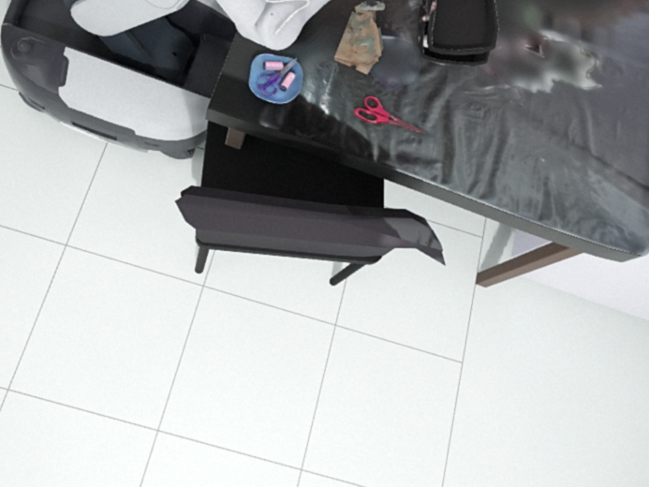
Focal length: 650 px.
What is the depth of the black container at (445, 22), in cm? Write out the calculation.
Actual size ≈ 19.2 cm
Opposite edges: (419, 11), (496, 13)
Apparent size = √((496 - 419)² + (13 - 11)²) = 77 px
Depth = focal length × actual size / apparent size = 650 × 19.2 / 77 = 162.1 cm
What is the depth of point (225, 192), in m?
1.289
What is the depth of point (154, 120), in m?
1.931
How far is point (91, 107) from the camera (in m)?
1.907
